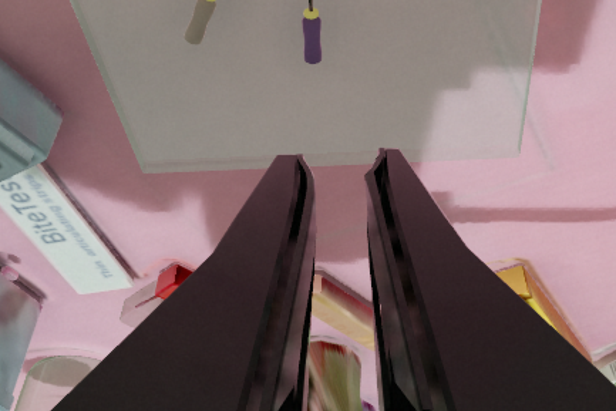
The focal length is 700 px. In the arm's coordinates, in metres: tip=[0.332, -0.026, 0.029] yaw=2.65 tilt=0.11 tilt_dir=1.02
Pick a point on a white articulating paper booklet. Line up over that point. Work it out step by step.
White articulating paper booklet: pixel (49, 215)
Going straight down, the gripper lands at: (344, 48)
Gap right in the image ≈ -0.078 m
Gap up in the image ≈ -0.059 m
Image right, in the arm's axes = (cos(yaw), sin(yaw)) = (cos(2.65), sin(2.65)) = (-0.882, 0.472)
Image up, in the arm's axes = (-sin(yaw), cos(yaw)) = (-0.472, -0.882)
Move = gap right × image right + gap up × image up = -0.078 × (-0.882, 0.472) + (-0.059) × (-0.472, -0.882) = (0.097, 0.015) m
Target = tip + move = (0.332, -0.026) + (0.097, 0.015) = (0.429, -0.011) m
Length of the move = √(0.097² + 0.015²) = 0.098 m
Lined up to begin with (within 0.02 m)? 0.098 ≥ 0.02, so no
